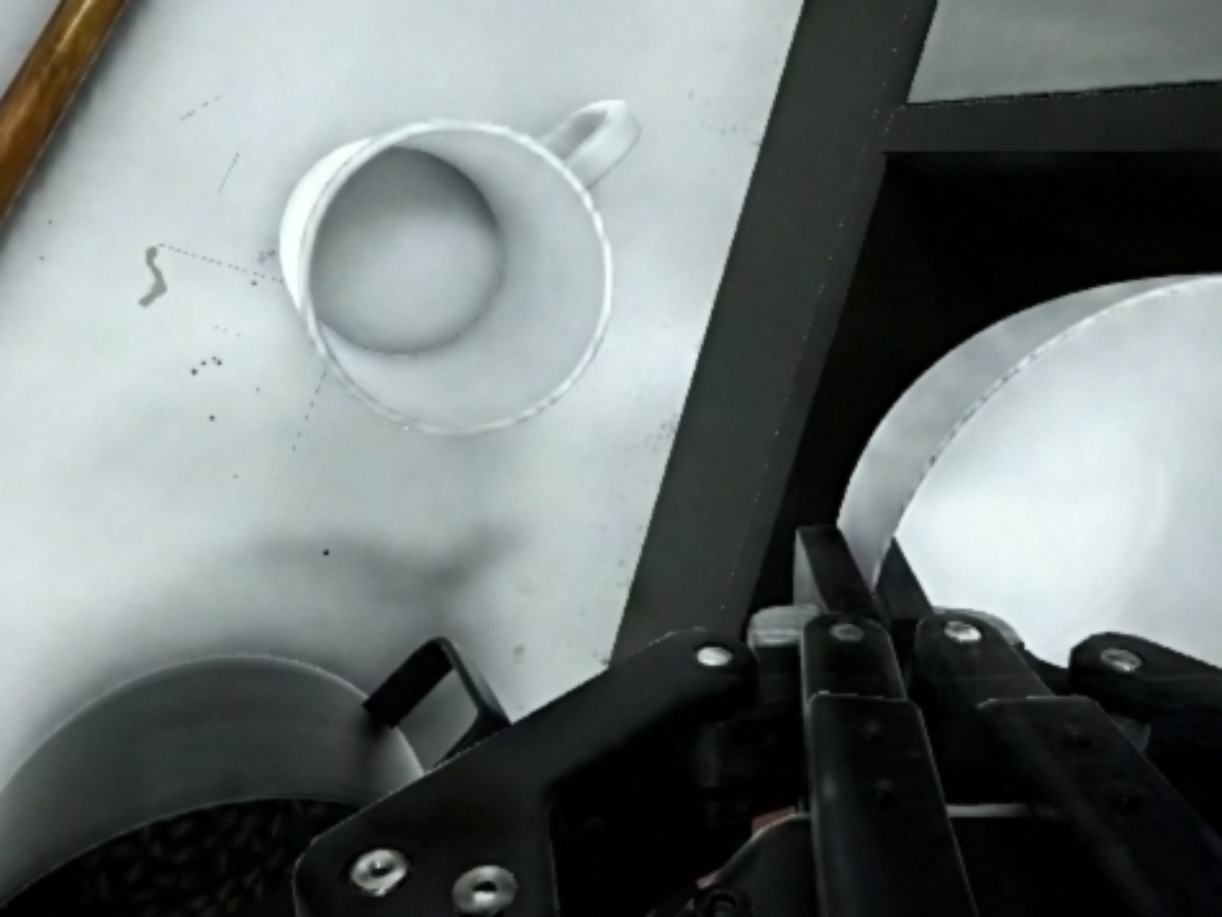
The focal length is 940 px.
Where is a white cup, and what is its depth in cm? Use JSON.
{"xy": [422, 240], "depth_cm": 27.5}
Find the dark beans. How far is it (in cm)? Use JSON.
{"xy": [250, 879], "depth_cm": 29.3}
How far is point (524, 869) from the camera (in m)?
0.081
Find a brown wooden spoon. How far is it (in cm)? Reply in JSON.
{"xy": [96, 11], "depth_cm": 22.1}
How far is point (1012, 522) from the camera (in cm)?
20.3
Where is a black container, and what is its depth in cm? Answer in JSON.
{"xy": [109, 748], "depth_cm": 22.6}
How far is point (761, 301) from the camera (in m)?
0.303
